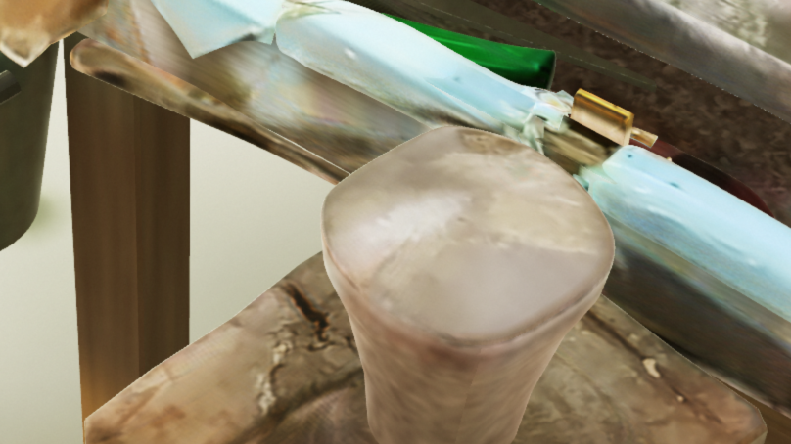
<question>I'm about to grab the anvil at (481, 226). How wide is it? (Unit: cm)</question>
<answer>7.5 centimeters</answer>
<question>Need depth of the anvil at (481, 226) from the camera. (Unit: cm)</question>
<answer>58.8 centimeters</answer>
